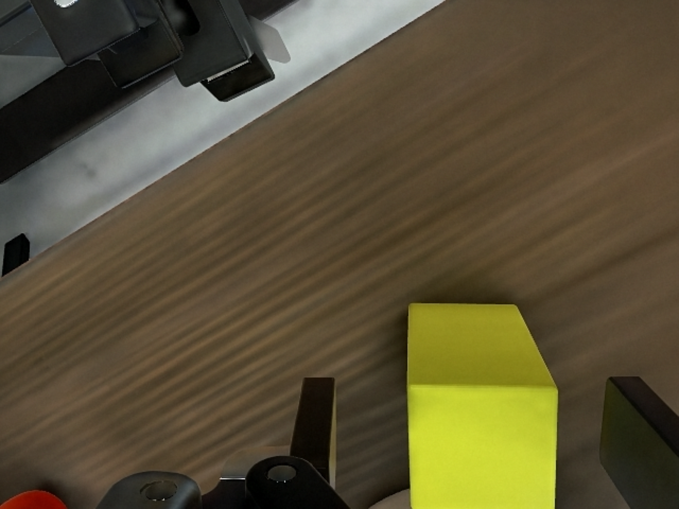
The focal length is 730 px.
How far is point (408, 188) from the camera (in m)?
0.20
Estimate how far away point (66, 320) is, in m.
0.21
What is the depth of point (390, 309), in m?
0.21
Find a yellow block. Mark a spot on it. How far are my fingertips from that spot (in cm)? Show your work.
Where the fingertips would meet: pixel (467, 406), depth ≈ 16.8 cm
Yellow block: pixel (455, 456), depth ≈ 15.2 cm
Ahead = object depth - fingertip depth = 15.2 - 16.8 = -1.6 cm
Right of the fingertips ≈ -0.5 cm
Down from the fingertips ≈ 0.7 cm
Straight-line distance = √(ahead² + right² + down²) = √((-1.6)² + (-0.5)² + 0.7²) = 1.8 cm
